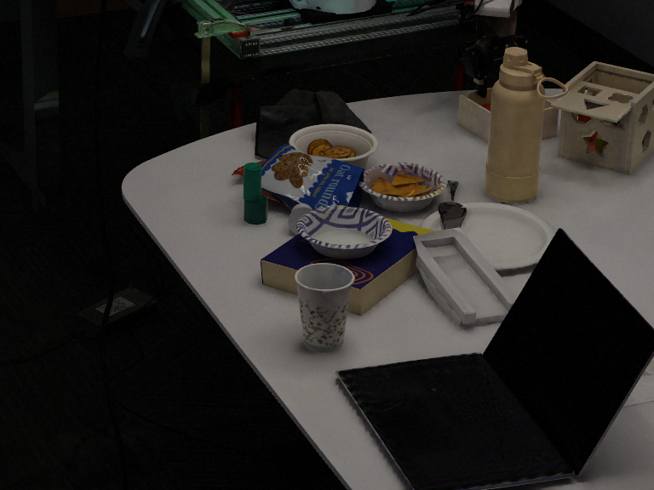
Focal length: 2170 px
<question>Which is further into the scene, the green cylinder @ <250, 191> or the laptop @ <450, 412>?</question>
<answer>green cylinder</answer>
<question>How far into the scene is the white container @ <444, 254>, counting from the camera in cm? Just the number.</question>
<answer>347</answer>
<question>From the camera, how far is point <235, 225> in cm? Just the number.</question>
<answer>361</answer>
